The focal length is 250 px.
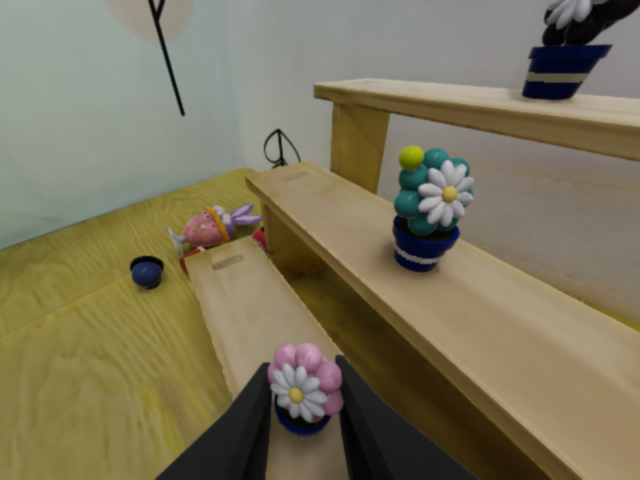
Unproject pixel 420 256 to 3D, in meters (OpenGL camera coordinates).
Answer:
(0.039, -0.007, -0.105)

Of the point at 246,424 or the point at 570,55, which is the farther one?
the point at 570,55

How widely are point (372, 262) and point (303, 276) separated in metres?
0.148

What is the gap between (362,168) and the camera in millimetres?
228

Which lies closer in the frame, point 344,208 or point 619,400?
point 619,400

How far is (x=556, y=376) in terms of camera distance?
80 mm

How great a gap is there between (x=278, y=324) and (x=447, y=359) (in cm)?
9.9

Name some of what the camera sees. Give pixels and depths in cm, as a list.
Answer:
- pink cup (206, 224): 26.9 cm
- toy (295, 386): 8.4 cm

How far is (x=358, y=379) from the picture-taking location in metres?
0.081

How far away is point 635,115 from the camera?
0.304ft

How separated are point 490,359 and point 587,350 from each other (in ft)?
0.105

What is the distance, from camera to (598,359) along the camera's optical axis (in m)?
0.085

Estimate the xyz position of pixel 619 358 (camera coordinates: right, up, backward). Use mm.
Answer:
(90, -36, -86)

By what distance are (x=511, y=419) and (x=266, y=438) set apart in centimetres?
7.4

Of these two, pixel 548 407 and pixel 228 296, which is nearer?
pixel 548 407

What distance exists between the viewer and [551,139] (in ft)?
0.325

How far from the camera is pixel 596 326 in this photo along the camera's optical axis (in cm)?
9.5

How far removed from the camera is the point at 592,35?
100 millimetres
